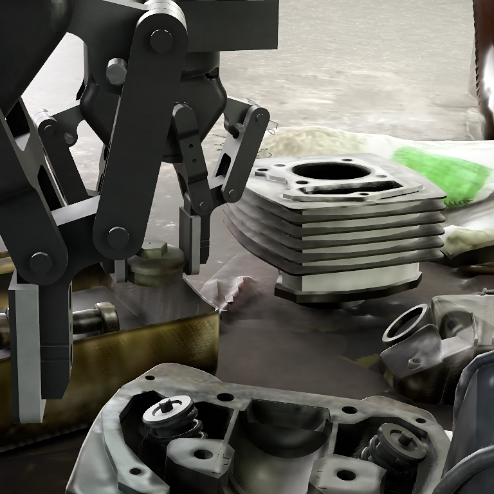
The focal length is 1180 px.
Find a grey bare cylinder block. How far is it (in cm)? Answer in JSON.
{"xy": [339, 245], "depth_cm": 78.8}
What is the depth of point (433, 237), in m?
0.835
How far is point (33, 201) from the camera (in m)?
0.272
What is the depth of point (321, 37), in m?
1.968
